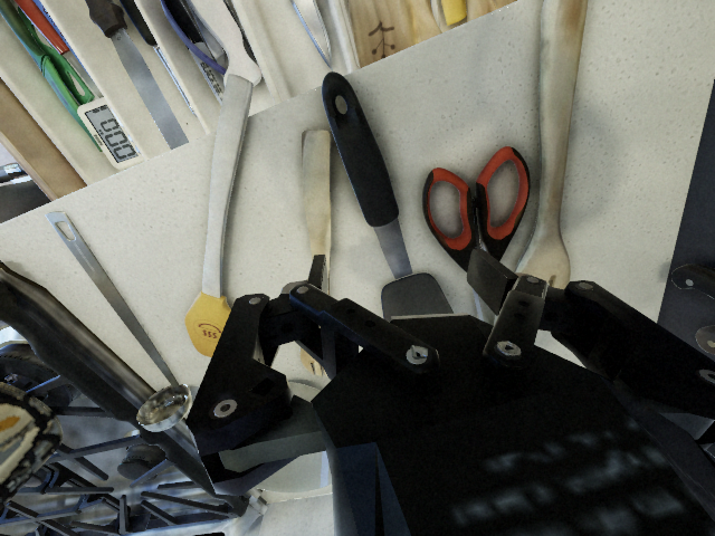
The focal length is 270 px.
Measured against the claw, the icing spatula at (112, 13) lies left.
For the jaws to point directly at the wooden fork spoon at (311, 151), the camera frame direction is up.
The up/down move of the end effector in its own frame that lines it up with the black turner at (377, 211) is 8 mm up.
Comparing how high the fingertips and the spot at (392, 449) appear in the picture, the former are higher.
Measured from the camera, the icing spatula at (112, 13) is 284 mm away.
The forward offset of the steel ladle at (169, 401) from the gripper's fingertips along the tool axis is 119 mm.
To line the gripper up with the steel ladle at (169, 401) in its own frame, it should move 285 mm to the left and 269 mm down.
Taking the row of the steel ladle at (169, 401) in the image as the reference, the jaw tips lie above it.
